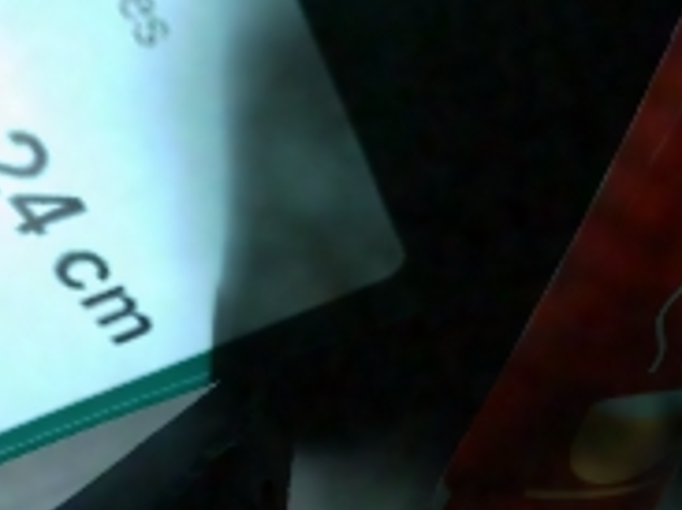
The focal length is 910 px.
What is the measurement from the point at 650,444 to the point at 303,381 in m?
0.037

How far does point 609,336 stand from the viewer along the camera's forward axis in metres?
0.077

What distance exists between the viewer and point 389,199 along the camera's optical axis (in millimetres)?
79

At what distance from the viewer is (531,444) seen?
0.084 m

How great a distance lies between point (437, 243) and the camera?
0.273ft

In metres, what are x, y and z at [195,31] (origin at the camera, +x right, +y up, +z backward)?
(-0.011, 0.017, -0.070)

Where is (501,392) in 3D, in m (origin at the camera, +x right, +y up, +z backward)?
(0.015, -0.013, -0.084)

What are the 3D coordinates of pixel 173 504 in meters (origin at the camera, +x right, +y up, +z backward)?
(-0.012, -0.018, -0.070)

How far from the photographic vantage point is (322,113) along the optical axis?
0.243 ft

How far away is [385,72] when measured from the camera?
0.073 meters

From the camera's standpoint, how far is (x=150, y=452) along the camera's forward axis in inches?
3.08

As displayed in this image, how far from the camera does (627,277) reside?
7.3 cm

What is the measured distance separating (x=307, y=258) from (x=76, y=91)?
0.077 ft

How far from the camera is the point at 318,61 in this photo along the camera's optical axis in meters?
0.072

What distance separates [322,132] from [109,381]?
32mm
